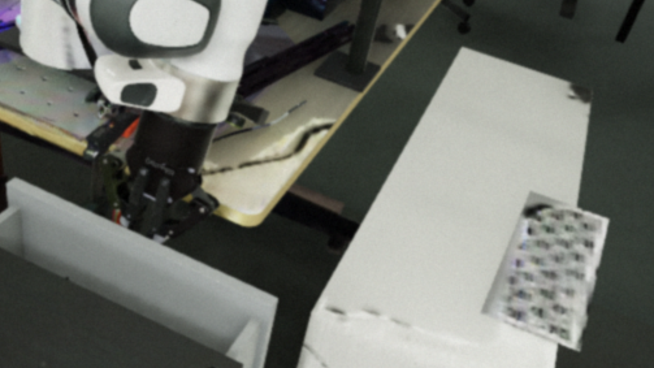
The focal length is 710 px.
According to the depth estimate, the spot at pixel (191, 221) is 72.8 cm from the camera.
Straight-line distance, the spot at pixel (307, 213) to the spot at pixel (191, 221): 110.4 cm.
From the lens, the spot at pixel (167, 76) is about 64.7 cm away.
